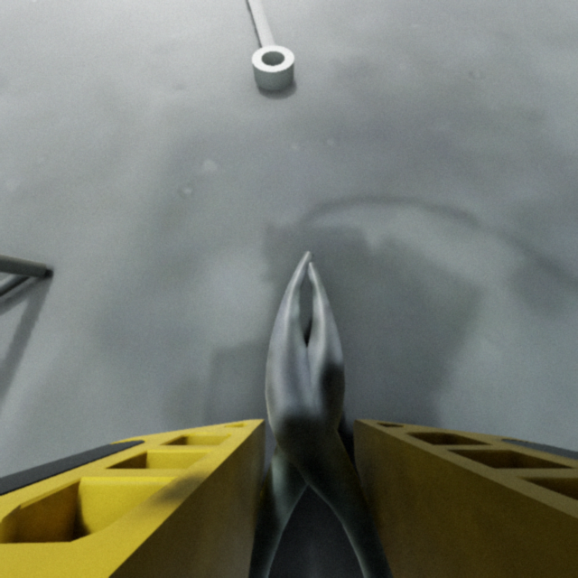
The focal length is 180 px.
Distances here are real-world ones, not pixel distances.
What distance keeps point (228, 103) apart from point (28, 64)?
0.604 feet

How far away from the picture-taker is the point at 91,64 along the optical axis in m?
0.15

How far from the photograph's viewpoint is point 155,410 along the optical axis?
0.08m

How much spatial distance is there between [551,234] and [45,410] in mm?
284

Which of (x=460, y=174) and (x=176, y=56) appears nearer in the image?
(x=460, y=174)

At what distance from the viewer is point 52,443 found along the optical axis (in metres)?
0.08

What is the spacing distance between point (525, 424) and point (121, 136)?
290mm

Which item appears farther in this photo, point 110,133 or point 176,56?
point 176,56

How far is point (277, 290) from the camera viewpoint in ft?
0.32

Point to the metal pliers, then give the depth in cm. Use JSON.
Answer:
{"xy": [319, 390], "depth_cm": 5.3}

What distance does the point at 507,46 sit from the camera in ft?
0.51

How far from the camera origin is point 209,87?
0.474 ft

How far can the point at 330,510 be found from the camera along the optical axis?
2.89 inches

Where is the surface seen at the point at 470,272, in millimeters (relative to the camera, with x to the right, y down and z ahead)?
(102, -9, 100)

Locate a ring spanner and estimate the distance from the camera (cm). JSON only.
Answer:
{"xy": [275, 60], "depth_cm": 14.3}

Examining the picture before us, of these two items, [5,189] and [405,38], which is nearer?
[5,189]

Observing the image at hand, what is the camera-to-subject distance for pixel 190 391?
0.281 feet

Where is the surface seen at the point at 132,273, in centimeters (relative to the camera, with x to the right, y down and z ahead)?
(-8.9, -0.9, 10.2)

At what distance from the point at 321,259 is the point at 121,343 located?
0.11 metres
